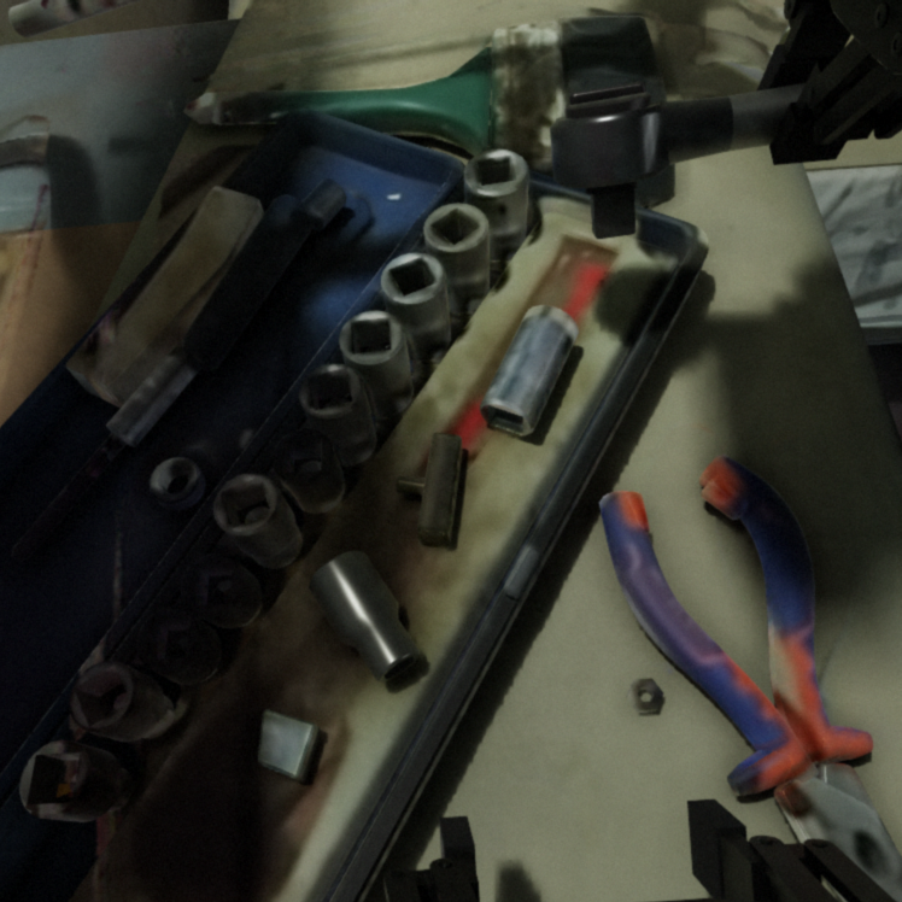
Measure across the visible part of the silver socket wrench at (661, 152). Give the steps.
Actual size ≈ 6.4 cm
Edges: (553, 172), (776, 133)
Size in pixels = √((776 − 553)² + (172 − 133)²) = 226 px
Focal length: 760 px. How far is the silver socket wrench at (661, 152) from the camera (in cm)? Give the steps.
Depth = focal length × actual size ÷ size in pixels = 760 × 6.4 ÷ 226 = 21.5 cm
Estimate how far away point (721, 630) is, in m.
0.257
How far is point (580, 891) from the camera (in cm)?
22.6
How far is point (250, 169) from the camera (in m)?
0.352
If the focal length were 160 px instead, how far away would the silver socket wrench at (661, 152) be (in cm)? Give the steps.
Depth = focal length × actual size ÷ size in pixels = 160 × 6.4 ÷ 226 = 4.5 cm
